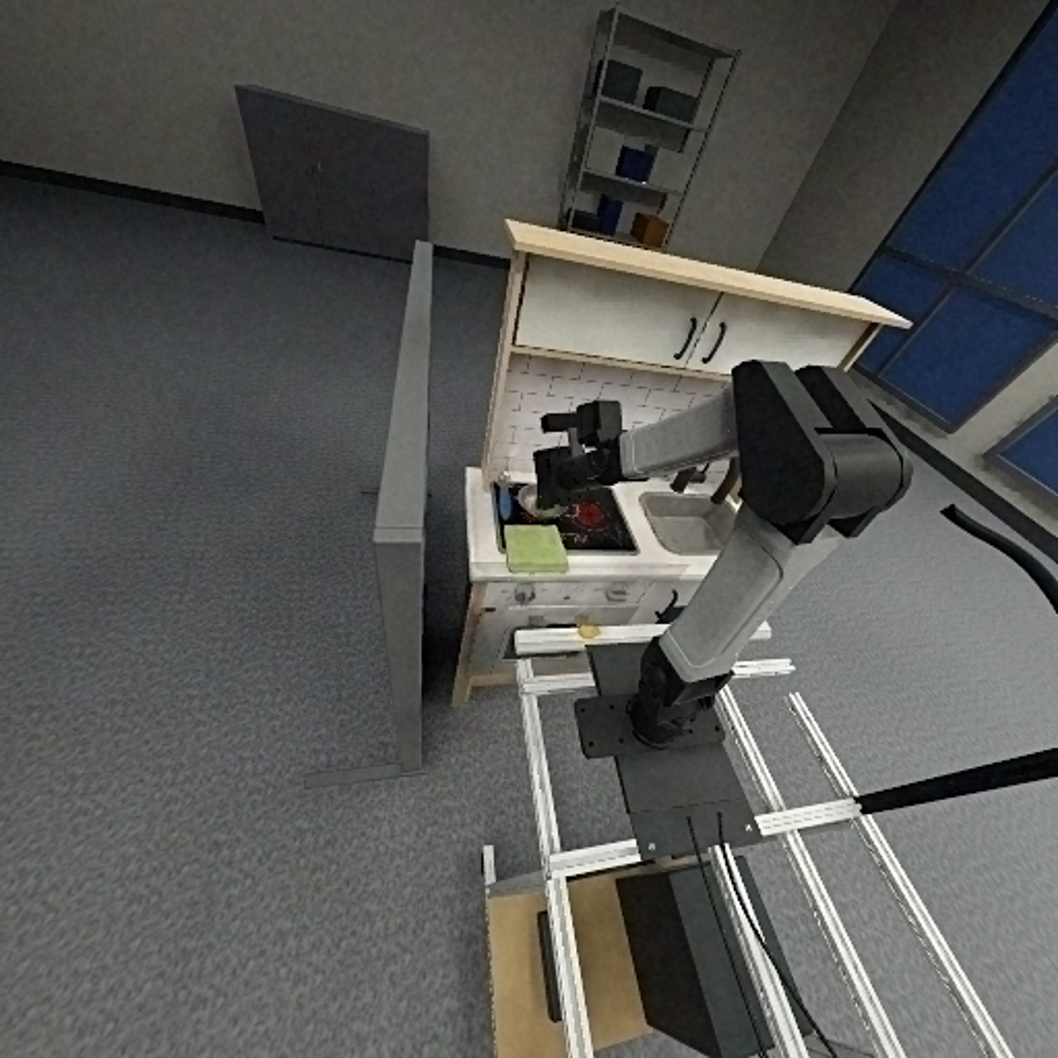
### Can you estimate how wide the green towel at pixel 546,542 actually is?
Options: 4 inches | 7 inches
4 inches

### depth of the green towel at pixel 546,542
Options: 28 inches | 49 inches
28 inches

